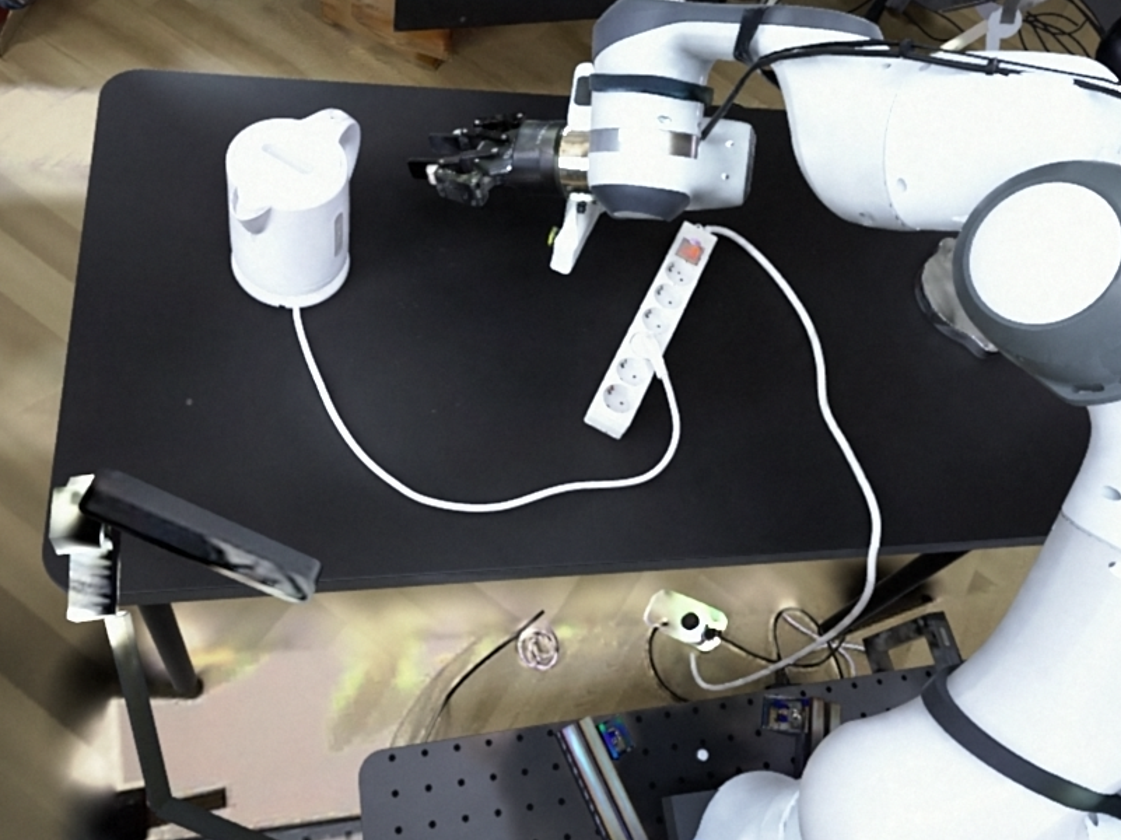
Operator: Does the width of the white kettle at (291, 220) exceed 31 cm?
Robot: no
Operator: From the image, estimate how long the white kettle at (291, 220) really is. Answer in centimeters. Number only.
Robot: 19.5
